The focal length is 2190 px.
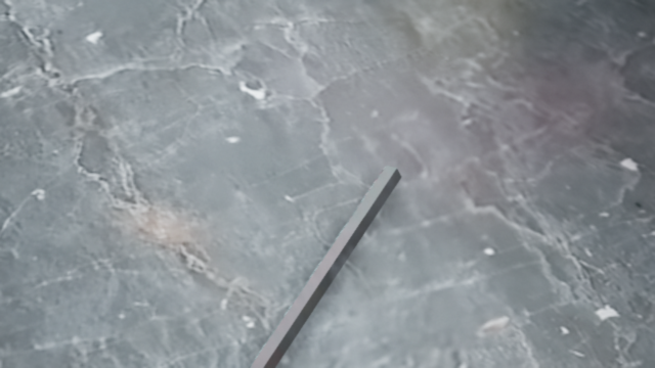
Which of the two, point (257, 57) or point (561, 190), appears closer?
point (561, 190)

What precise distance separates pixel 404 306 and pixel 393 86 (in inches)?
3.18

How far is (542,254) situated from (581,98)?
0.196 ft

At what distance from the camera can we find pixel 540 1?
0.575 m

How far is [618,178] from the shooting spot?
1.702 ft

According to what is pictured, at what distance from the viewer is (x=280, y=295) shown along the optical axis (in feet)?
1.598

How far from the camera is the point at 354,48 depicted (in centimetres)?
55.9

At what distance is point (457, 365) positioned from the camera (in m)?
0.470

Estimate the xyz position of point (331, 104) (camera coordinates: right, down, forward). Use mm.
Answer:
(1, -20, 541)

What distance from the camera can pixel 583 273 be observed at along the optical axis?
1.617ft

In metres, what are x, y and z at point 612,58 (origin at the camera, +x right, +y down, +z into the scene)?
(0.072, -0.032, 0.555)

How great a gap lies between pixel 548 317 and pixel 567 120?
0.071m

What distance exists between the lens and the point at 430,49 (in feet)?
1.833

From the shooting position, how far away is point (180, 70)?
55.2 centimetres

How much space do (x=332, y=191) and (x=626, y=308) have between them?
0.076 meters

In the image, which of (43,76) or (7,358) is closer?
(7,358)

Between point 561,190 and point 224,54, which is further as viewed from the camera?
point 224,54

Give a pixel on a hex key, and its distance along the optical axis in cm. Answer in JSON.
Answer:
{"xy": [337, 251], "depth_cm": 49.1}
